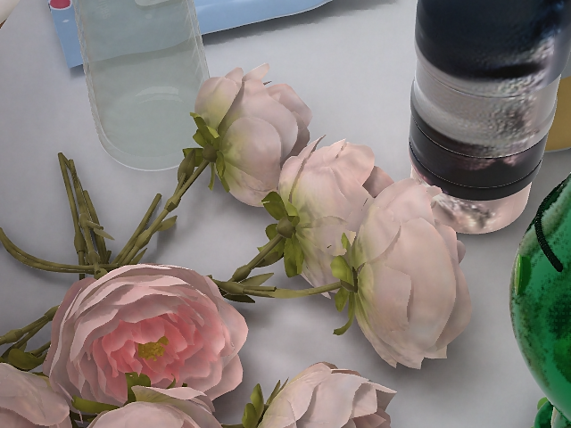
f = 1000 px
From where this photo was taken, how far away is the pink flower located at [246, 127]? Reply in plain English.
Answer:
The camera is 21.4 inches from the pink flower located at [246, 127].
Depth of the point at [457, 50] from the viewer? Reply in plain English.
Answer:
It's roughly 18.5 inches from the lens.
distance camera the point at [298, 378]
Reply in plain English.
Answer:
Close to 17.9 inches.
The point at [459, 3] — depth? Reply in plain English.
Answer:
Maybe 18.1 inches.
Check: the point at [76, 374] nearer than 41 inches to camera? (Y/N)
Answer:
Y
